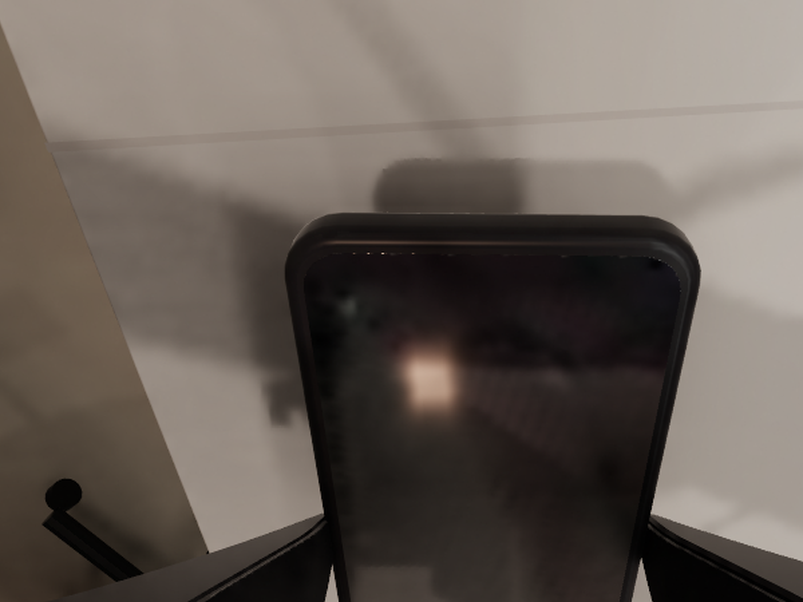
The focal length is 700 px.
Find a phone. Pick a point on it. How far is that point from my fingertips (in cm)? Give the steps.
Where the fingertips would meet: pixel (485, 527), depth ≈ 17.3 cm
Phone: pixel (475, 380), depth ≈ 13.8 cm
Ahead = object depth - fingertip depth = 13.8 - 17.3 = -3.5 cm
Right of the fingertips ≈ -0.3 cm
Down from the fingertips ≈ -4.1 cm
Distance = √(ahead² + right² + down²) = √((-3.5)² + (-0.3)² + (-4.1)²) = 5.4 cm
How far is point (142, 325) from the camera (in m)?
0.210
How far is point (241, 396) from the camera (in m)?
0.223
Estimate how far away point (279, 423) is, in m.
0.229
